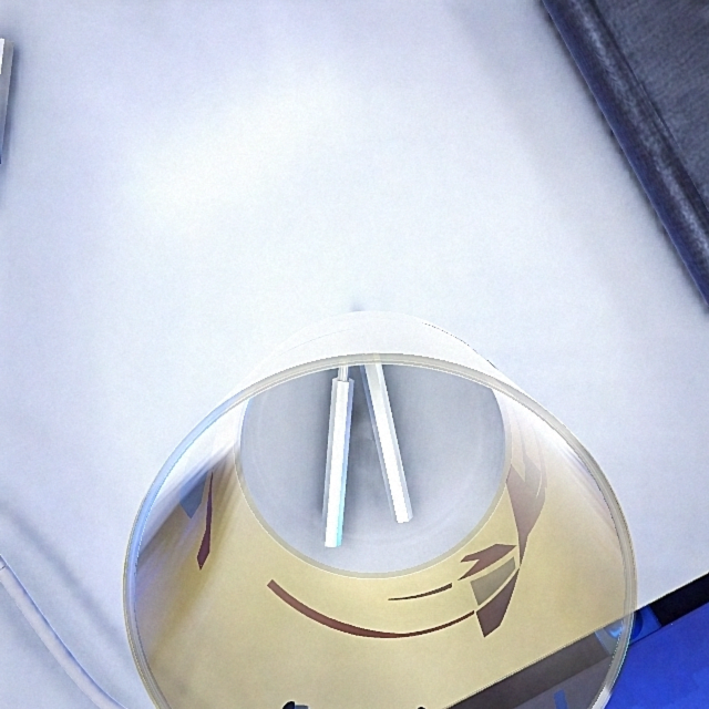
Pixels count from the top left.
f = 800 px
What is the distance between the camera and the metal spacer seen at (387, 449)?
20.4 cm

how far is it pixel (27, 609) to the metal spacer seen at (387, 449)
9.9 cm

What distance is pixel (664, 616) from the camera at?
86.3 cm

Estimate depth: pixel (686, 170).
17.8 cm

